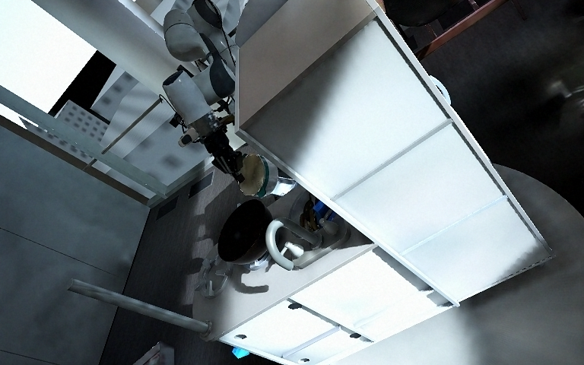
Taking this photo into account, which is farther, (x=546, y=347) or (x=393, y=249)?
(x=546, y=347)

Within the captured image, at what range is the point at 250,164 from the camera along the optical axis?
1.179 m

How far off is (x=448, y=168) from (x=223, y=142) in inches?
25.12

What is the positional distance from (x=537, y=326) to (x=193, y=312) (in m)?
0.864

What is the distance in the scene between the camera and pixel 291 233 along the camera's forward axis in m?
0.960

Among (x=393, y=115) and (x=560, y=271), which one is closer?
(x=393, y=115)

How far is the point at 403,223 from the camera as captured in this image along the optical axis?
753 mm

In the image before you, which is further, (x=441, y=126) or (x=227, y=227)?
(x=227, y=227)

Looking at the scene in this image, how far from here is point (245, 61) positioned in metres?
0.698

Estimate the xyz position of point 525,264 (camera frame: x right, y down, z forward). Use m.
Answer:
(0.547, 0.191, 0.900)

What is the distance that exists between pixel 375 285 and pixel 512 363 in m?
0.364

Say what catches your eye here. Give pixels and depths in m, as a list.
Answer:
- large white cabinet [369,163]: 0.639 m
- black wok [233,247]: 1.010 m

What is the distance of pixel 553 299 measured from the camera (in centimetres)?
90.2

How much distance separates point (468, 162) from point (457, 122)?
98 millimetres

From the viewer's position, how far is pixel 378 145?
2.022ft

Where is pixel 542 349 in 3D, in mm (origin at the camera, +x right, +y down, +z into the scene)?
(565, 376, 867)

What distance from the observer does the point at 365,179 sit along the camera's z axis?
26.00 inches

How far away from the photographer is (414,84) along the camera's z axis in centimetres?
54.8
